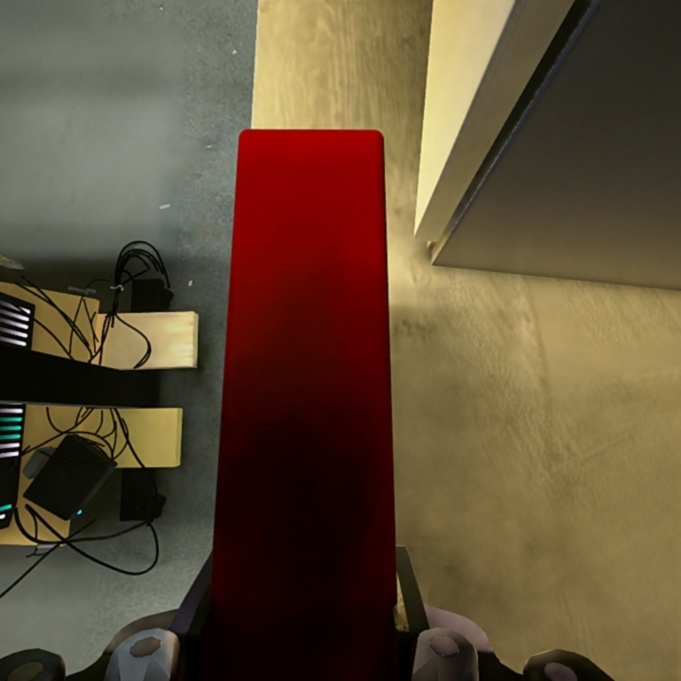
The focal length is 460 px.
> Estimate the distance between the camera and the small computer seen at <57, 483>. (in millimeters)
994 mm
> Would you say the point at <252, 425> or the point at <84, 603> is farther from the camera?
The point at <84, 603>
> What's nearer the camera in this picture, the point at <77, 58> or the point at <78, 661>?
The point at <78, 661>
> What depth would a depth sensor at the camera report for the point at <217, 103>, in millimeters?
1332 mm
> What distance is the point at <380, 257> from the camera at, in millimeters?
120 mm
